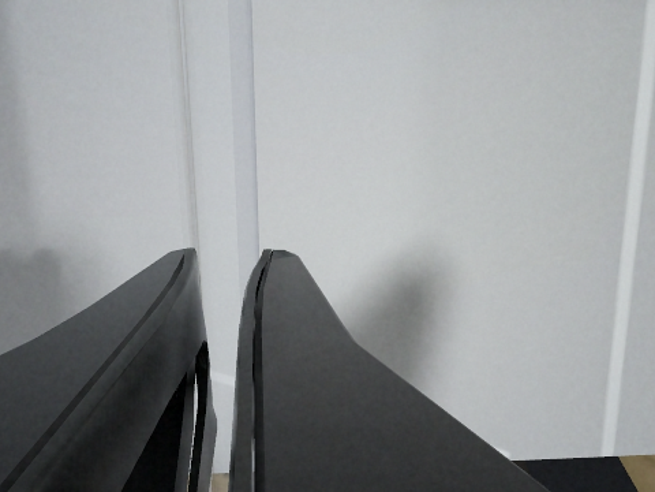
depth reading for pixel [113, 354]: 6.3 cm
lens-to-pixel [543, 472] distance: 37.0 cm
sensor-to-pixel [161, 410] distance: 7.2 cm
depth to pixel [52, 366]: 6.0 cm
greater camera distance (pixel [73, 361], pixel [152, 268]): Pixel [152, 268]
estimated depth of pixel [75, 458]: 4.9 cm
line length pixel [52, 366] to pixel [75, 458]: 1.3 cm
